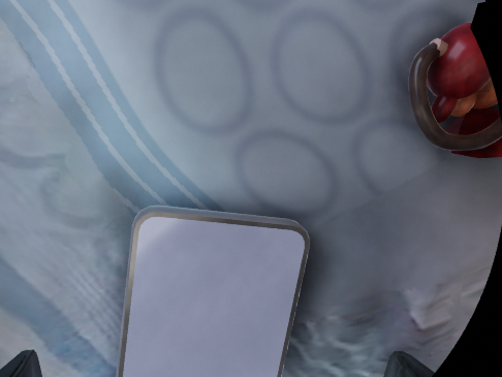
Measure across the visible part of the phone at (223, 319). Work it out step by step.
Actual span: about 7.5 cm
Edge pixels: (123, 309), (292, 327)
Apparent span = sqrt((292 - 123)^2 + (327 - 309)^2) = 170 px
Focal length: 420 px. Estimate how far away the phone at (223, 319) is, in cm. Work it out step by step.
Distance from the camera = focal length * actual span / apparent span = 420 * 7.5 / 170 = 18.5 cm
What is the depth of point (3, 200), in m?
0.17
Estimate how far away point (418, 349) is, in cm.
21.1
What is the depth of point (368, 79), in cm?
17.1
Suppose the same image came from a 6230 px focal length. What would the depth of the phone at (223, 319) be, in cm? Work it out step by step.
Distance from the camera = focal length * actual span / apparent span = 6230 * 7.5 / 170 = 274.9 cm
